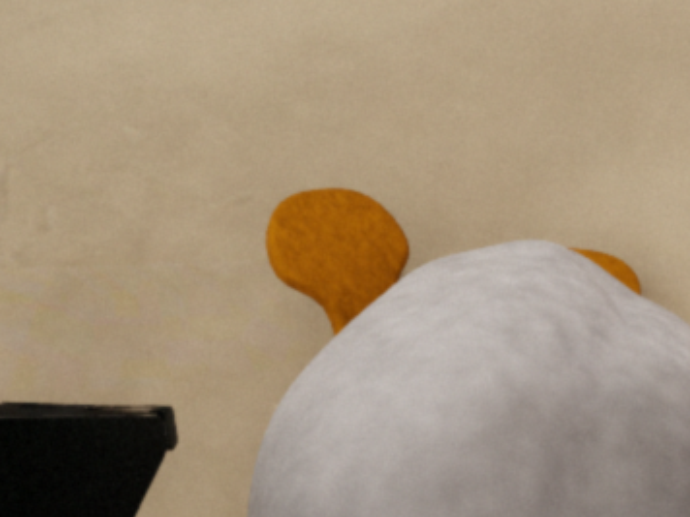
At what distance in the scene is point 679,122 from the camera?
16.4cm

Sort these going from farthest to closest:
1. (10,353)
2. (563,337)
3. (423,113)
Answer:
1. (423,113)
2. (10,353)
3. (563,337)

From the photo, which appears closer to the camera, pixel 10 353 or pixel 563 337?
pixel 563 337

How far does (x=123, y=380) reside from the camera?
0.144m

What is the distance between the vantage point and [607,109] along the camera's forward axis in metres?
0.172

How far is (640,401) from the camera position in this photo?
6.1cm

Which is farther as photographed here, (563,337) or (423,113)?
(423,113)

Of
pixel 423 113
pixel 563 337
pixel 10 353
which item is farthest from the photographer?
pixel 423 113

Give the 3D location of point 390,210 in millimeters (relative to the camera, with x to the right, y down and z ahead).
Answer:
(12, -11, 162)

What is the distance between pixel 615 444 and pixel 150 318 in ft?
0.380

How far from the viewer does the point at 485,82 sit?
0.613 feet

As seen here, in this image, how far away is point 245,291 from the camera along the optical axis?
154 millimetres

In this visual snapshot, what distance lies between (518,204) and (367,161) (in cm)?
4.0

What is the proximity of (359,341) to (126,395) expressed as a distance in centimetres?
8.0

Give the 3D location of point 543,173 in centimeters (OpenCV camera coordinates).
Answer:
(4.9, -2.1, 16.1)

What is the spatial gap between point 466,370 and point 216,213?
11.7 centimetres

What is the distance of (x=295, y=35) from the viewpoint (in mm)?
215

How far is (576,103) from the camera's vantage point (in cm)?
17.5

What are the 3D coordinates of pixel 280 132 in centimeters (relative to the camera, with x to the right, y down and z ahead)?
(-1.5, -3.2, 18.7)

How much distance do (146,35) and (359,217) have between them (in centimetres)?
13.7

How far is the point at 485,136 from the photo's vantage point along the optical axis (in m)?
0.173
